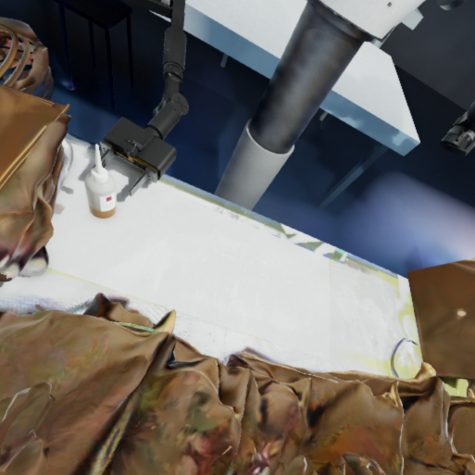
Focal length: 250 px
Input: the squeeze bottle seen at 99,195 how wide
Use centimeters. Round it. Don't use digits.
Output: Six centimetres
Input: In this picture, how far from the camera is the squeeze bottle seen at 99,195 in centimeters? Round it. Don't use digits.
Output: Fifty centimetres
